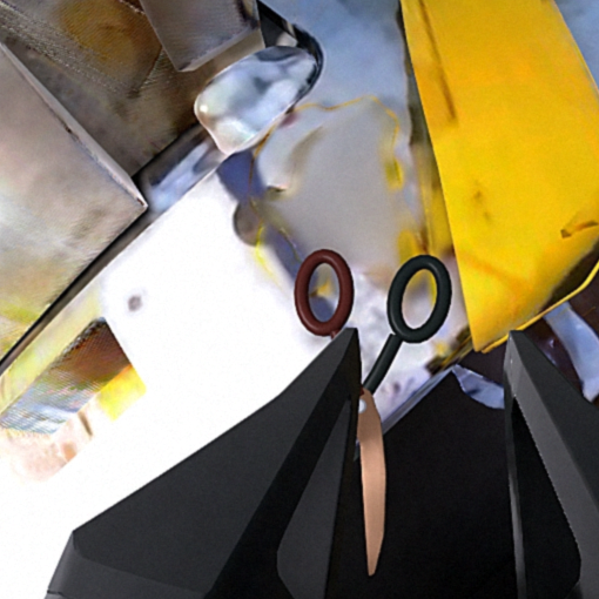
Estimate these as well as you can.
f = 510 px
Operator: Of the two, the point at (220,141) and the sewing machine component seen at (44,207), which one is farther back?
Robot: The point at (220,141)
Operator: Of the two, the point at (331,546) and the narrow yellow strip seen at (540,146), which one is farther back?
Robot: The narrow yellow strip seen at (540,146)
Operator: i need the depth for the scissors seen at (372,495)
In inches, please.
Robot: 5.9 inches
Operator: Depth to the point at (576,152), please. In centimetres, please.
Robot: 15.6 centimetres
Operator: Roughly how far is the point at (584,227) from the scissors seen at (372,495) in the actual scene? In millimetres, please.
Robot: 113 millimetres
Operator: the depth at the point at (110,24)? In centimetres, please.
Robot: 14.8 centimetres
